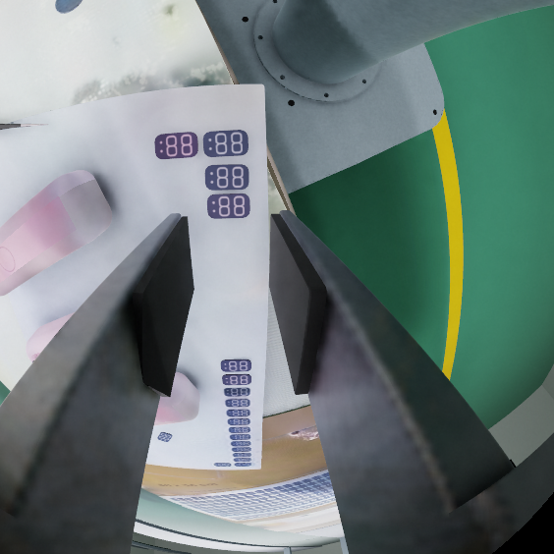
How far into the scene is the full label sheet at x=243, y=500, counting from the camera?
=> Roughly 31.9 cm.
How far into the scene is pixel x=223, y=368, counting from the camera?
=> Roughly 15.5 cm.
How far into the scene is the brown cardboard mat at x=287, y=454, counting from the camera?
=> Roughly 23.5 cm.
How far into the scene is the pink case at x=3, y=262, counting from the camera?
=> Roughly 8.1 cm.
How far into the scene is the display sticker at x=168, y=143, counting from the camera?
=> Roughly 9.2 cm.
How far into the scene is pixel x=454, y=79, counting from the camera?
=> Roughly 69.9 cm.
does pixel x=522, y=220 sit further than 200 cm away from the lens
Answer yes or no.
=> No.
